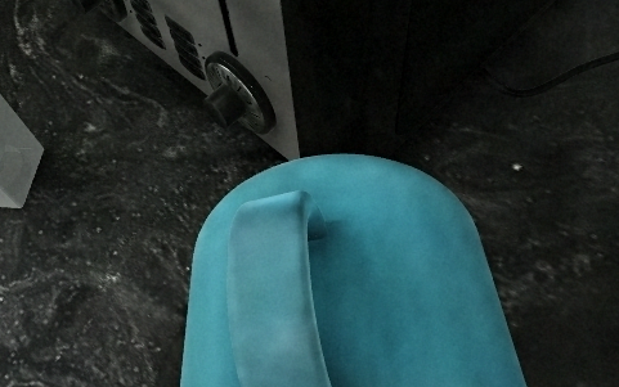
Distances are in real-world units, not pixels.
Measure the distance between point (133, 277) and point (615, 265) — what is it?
253 mm

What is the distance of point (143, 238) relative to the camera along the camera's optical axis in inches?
12.94

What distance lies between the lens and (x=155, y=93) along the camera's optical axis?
0.383m

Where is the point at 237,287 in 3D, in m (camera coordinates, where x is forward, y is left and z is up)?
(0.096, 0.012, -0.016)

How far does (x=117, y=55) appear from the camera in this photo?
403mm

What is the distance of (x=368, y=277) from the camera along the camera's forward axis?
0.123 m

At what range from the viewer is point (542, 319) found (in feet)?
0.965

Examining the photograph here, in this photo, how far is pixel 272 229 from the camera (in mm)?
102

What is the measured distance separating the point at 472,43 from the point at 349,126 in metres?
0.091

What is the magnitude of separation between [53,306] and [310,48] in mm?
202

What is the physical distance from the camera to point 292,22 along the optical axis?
23.0 centimetres

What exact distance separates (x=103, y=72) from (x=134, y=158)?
0.081m

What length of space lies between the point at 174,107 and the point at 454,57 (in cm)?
17.7

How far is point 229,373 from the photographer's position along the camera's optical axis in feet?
0.384

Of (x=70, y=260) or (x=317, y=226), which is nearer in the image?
(x=317, y=226)

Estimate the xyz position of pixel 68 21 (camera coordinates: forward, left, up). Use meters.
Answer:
(0.425, 0.182, 0.130)

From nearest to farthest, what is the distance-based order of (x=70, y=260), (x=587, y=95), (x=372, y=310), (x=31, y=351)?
(x=372, y=310) < (x=31, y=351) < (x=70, y=260) < (x=587, y=95)

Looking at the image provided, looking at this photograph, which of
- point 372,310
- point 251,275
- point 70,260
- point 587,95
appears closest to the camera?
point 251,275

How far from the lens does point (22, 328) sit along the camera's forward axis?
1.000 ft

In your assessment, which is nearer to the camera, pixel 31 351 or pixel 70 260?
pixel 31 351

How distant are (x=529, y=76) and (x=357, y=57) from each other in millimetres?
176

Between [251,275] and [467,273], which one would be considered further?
[467,273]

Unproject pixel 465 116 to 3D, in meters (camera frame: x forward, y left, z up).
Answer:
(0.358, -0.092, 0.046)
